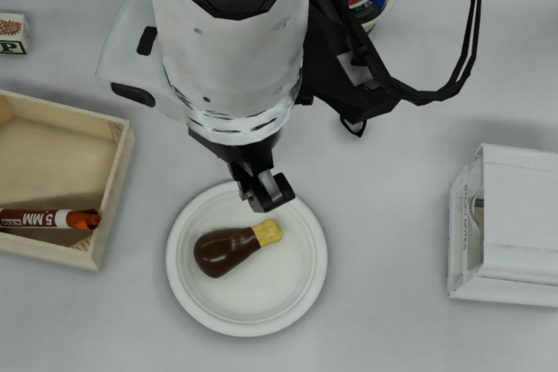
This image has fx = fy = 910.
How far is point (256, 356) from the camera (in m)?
0.849
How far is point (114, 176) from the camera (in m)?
0.812
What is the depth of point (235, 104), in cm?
55.1
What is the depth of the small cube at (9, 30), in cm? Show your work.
Physical size ≈ 4.0 cm
Opposite edges: (8, 53), (10, 13)
Size in the image = √((10 − 8)² + (53 − 13)²) = 40 px
Distance = focal length × physical size ÷ size in the image = 910 × 4.0 ÷ 40 = 91.0 cm
